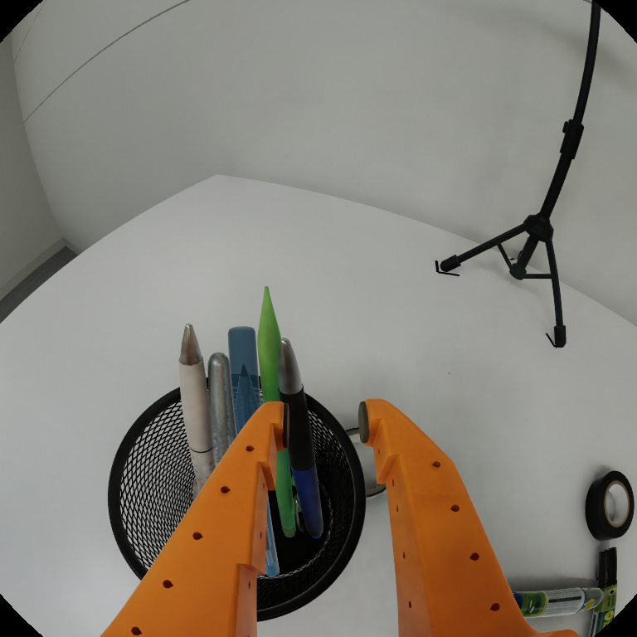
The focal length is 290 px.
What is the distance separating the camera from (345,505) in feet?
0.325

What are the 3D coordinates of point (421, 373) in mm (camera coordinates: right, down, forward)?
(87, 46, 231)

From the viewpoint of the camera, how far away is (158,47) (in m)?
0.367

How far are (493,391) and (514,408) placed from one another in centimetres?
2.6

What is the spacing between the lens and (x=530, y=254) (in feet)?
0.891

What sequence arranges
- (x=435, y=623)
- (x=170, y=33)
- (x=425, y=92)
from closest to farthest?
(x=435, y=623) → (x=425, y=92) → (x=170, y=33)

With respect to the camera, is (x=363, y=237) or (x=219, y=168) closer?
(x=363, y=237)

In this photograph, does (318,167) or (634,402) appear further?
(318,167)

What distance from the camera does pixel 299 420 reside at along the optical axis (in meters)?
0.093

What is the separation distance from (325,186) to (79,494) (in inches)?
20.49

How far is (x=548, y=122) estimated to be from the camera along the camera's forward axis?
8.70 inches

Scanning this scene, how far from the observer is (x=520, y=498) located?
5.95 inches

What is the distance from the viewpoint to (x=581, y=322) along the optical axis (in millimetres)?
282

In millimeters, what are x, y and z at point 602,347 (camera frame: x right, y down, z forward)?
(377, 38, 252)

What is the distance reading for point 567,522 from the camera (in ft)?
0.417

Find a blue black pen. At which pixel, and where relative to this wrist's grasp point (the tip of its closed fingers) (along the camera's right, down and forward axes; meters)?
(309, 506), offset (-0.009, 0.067, 0.047)

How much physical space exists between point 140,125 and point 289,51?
0.499 metres

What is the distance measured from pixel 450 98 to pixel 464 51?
72 millimetres
